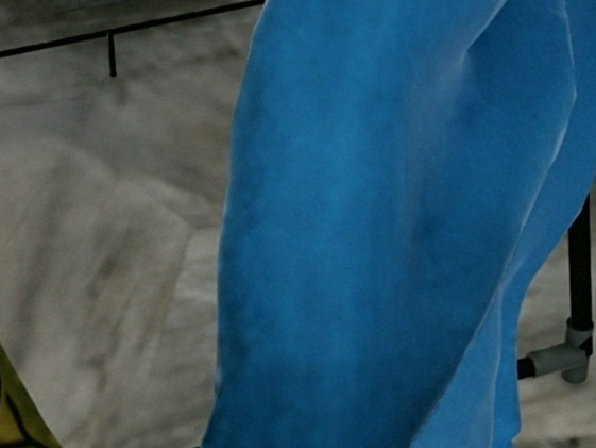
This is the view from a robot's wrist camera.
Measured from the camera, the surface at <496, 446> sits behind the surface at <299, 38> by 41.5 cm.
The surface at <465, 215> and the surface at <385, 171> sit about 2.6 cm from each other.
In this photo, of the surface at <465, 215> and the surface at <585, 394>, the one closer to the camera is the surface at <465, 215>.
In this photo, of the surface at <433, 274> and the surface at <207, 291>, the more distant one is the surface at <207, 291>.
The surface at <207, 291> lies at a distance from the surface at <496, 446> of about 59.0 cm.
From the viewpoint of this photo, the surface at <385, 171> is 10.0 cm away.
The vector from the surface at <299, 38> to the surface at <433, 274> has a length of 2.8 cm.
